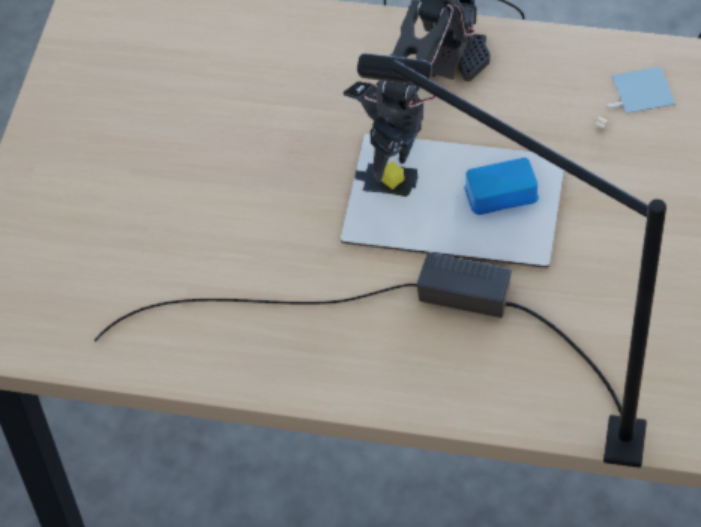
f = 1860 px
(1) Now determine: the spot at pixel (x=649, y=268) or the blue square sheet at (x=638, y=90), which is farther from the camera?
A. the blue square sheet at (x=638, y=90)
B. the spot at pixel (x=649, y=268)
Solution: A. the blue square sheet at (x=638, y=90)
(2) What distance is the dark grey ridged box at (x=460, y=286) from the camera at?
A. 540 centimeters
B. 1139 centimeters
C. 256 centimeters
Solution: C. 256 centimeters
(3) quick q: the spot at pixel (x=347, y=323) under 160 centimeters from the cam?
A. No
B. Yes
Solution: A. No
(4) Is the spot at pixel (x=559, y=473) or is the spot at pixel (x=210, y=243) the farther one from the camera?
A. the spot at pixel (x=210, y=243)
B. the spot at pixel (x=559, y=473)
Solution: B. the spot at pixel (x=559, y=473)
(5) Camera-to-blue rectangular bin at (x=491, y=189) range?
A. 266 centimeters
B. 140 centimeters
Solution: A. 266 centimeters
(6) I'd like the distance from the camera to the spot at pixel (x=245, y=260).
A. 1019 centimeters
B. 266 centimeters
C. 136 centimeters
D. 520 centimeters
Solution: B. 266 centimeters
